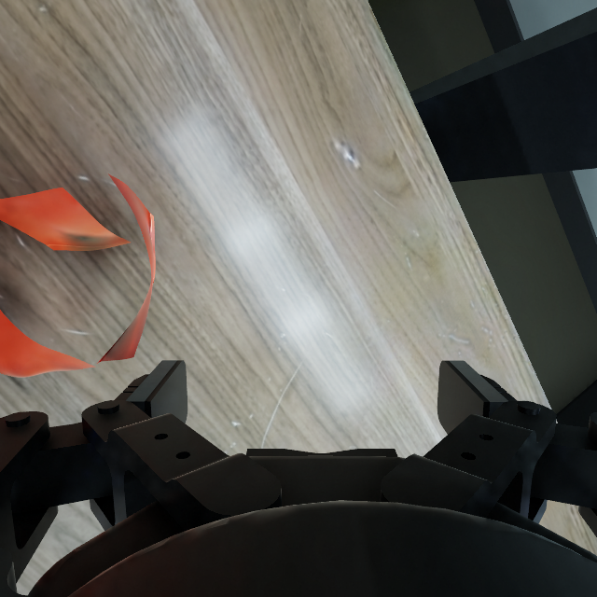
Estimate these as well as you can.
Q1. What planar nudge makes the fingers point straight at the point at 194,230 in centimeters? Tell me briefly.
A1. 7.4 cm left and 4.5 cm up, roughly.

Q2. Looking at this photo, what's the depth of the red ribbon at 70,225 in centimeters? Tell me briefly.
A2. About 22.8 cm from the camera.

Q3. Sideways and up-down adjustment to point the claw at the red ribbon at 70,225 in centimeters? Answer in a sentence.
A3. Move the gripper 11.6 cm left and 5.2 cm up.

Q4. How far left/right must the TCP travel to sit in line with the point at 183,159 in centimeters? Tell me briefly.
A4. 7.9 cm left.

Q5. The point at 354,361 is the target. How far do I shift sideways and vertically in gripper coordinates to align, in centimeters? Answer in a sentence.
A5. The in-plane displacement from the gripper axis to the point at 354,361 amounts to 3.9 cm right and 5.8 cm down.

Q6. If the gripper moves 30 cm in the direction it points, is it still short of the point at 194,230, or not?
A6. no

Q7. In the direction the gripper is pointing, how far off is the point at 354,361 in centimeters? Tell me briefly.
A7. Around 19.4 cm forward.

